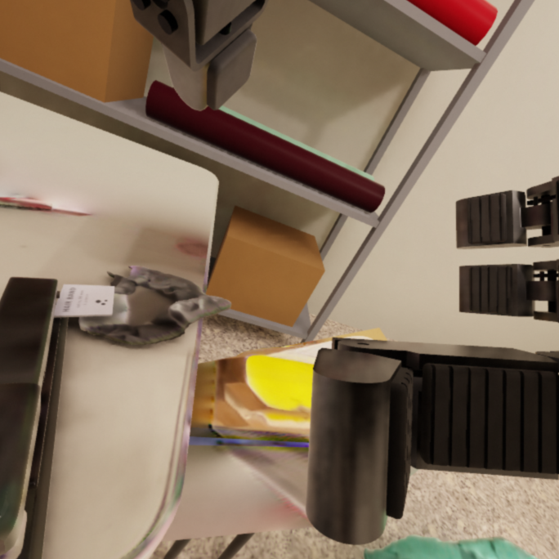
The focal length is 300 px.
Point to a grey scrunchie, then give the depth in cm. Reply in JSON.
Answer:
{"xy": [162, 319], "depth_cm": 24.2}

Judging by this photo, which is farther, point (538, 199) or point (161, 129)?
point (161, 129)

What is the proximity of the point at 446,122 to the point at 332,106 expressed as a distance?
458 millimetres

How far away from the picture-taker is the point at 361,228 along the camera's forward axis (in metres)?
1.413

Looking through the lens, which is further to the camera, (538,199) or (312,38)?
(312,38)

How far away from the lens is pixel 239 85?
98mm

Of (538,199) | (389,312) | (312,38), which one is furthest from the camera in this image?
(389,312)

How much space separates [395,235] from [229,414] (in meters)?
1.383

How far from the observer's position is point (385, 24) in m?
0.821

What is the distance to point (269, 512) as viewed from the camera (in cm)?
32.5

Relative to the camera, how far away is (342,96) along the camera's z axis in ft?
3.642

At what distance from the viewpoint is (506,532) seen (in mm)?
1084

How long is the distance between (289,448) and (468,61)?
103.0cm

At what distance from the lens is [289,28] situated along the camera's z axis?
39.23 inches

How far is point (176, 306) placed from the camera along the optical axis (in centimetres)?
25.5

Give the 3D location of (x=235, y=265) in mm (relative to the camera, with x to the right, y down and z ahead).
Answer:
(-156, -52, 1098)

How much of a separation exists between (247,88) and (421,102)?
66.3 cm

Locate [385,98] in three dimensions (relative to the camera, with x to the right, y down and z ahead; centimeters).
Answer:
(40.3, -68.6, 111.8)
